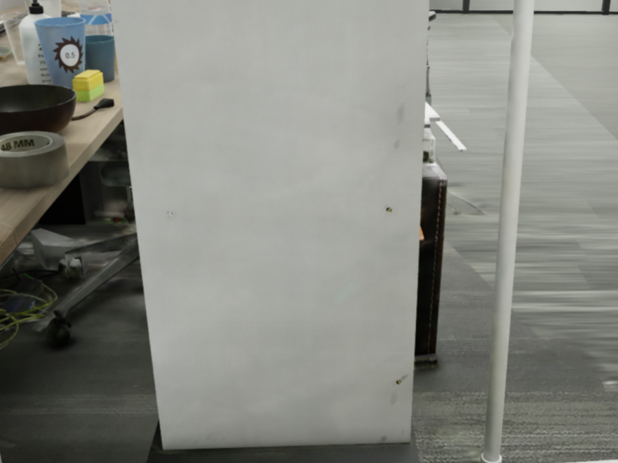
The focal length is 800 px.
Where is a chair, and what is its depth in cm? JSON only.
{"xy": [127, 244], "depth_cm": 224.6}
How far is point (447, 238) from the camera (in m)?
2.664
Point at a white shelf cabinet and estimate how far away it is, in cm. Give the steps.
Position in the image: (315, 152)
Edges: (135, 217), (420, 217)
Size in pixels = 420 - 135 = 285 px
True size: about 29.5 cm
Distance = focal length * true size / size in pixels = 800 * 29.5 / 285 = 82.8 cm
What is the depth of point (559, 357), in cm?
202.1
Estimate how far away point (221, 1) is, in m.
0.742
